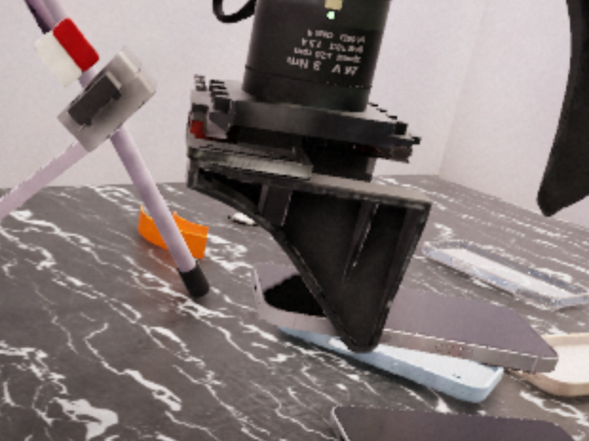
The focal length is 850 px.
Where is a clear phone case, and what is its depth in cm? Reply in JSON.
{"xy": [455, 253], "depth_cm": 86.5}
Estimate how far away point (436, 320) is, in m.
0.417
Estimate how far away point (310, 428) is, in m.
0.486
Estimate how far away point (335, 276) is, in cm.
37.4
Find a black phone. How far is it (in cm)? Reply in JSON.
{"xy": [515, 341], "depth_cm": 41.1}
